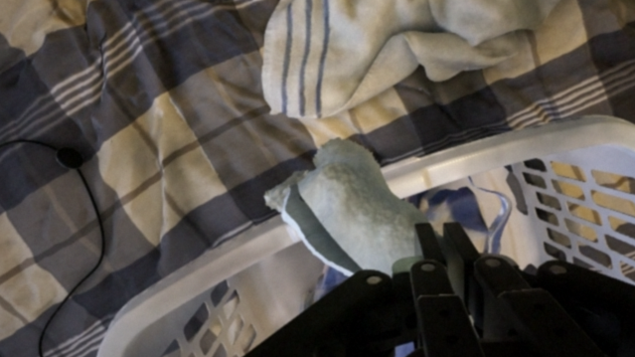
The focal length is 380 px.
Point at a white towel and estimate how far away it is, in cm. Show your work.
Position in the image: (331, 4)
Edge pixels: (268, 21), (544, 21)
Span in pixels = 544 - 268 = 276 px
True span ~ 34.6 cm
Depth = focal length * true span / span in pixels = 380 * 34.6 / 276 = 47.6 cm
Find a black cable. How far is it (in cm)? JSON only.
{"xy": [73, 158], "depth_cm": 50.0}
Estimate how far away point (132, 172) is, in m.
0.523
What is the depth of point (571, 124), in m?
0.343
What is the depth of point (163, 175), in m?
0.523
